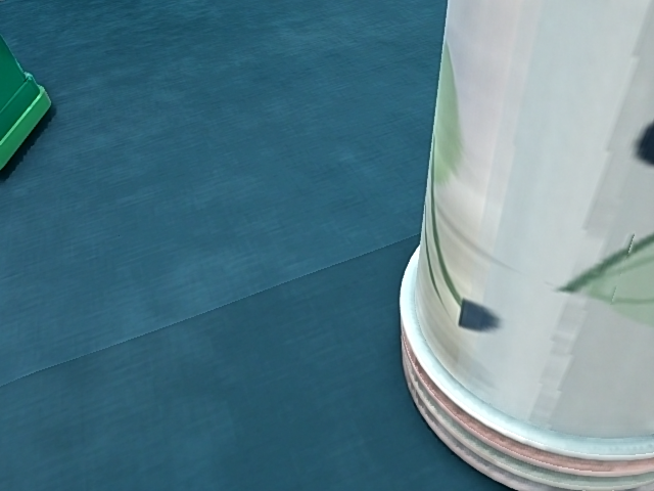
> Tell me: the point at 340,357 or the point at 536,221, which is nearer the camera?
the point at 536,221
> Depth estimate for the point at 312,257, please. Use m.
around 0.170 m
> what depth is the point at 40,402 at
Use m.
around 0.142 m
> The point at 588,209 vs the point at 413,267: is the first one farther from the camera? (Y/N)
N
